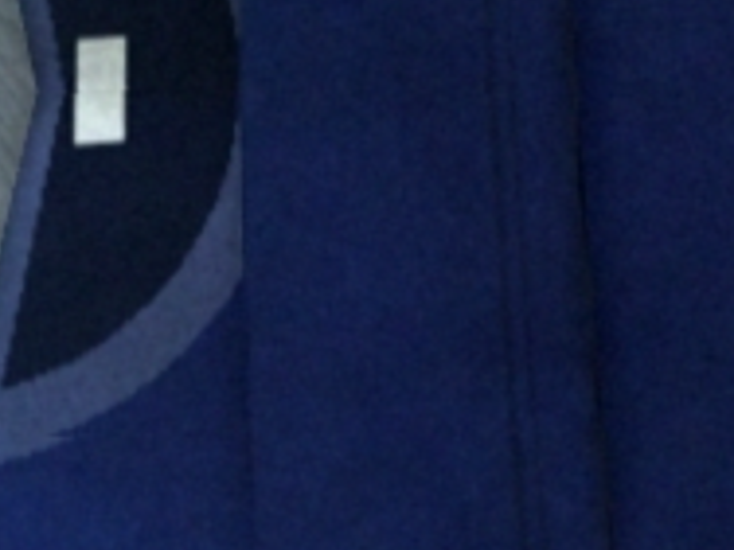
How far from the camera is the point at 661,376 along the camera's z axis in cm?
17.0

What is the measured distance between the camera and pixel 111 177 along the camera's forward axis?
220 millimetres

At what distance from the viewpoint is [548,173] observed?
17.9cm

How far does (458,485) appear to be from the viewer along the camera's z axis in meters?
0.177

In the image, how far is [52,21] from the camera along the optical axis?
230mm

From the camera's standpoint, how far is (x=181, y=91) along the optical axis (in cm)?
21.8

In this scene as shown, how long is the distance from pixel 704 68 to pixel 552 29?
0.119ft

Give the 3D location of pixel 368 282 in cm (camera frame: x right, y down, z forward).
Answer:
(0.2, 0.2, 18.9)

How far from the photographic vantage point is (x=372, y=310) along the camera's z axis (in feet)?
0.615

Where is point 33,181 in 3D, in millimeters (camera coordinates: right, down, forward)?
(-74, -22, 225)

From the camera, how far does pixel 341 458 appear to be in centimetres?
18.5

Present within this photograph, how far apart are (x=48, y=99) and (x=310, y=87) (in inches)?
2.65

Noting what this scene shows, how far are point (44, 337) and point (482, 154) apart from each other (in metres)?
0.110

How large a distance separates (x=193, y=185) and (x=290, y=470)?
0.236 feet

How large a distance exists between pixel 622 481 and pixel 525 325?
0.132 ft

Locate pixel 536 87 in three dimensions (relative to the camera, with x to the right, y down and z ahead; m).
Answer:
(0.039, -0.043, 0.183)

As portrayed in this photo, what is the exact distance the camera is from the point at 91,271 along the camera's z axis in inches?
8.57
